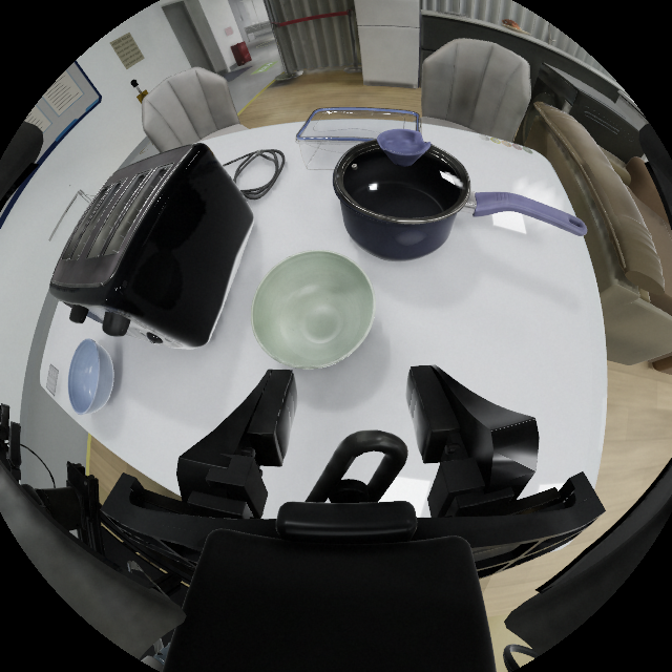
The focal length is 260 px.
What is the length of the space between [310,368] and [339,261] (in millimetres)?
123

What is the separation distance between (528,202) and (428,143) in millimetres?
134

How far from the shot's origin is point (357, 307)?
29.8 centimetres

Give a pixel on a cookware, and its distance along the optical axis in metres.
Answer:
[405, 190], 0.235 metres

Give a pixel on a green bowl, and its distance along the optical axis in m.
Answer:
(308, 308), 0.315 m

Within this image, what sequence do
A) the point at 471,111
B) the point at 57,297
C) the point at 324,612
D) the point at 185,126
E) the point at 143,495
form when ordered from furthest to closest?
1. the point at 185,126
2. the point at 471,111
3. the point at 57,297
4. the point at 143,495
5. the point at 324,612

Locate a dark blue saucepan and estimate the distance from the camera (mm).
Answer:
(393, 246), 288 mm

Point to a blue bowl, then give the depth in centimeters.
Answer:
(83, 392), 31.6 centimeters

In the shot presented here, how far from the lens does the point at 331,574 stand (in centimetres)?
2.3

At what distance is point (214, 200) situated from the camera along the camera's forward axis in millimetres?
265

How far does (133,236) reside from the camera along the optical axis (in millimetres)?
184

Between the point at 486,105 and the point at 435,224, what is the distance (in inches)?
42.15

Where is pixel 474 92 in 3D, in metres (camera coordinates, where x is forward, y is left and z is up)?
(0.648, -0.584, 1.028)

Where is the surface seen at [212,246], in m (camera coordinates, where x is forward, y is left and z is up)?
(0.282, 0.151, 0.110)

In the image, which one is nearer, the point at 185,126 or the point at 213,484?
the point at 213,484

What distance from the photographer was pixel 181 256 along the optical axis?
0.778 feet

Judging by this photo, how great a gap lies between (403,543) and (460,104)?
1357 mm

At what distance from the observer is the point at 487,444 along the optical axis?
5.8 cm

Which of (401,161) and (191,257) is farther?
(191,257)

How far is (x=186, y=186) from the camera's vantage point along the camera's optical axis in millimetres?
217

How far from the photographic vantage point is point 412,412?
10.2 cm
